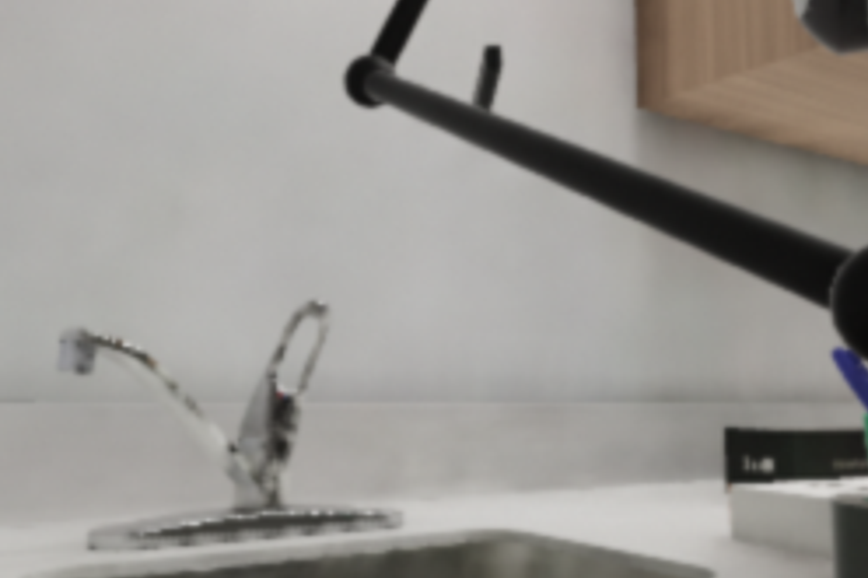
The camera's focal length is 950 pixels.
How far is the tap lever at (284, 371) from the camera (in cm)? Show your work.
Real size ≈ 13.3 cm
Opposite edges: (258, 465), (305, 301)
Size in pixels = √((305 - 258)² + (465 - 301)²) = 171 px
Depth = focal length · real size / size in pixels = 950 · 13.3 / 171 = 73.9 cm
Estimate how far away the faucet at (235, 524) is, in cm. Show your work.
Real size ≈ 23.7 cm
Opposite edges: (88, 536), (395, 511)
Size in pixels = √((395 - 88)² + (536 - 511)²) = 308 px
Depth = focal length · real size / size in pixels = 950 · 23.7 / 308 = 73.1 cm
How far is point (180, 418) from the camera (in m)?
0.688
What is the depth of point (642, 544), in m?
0.718
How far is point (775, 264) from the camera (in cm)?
20.7
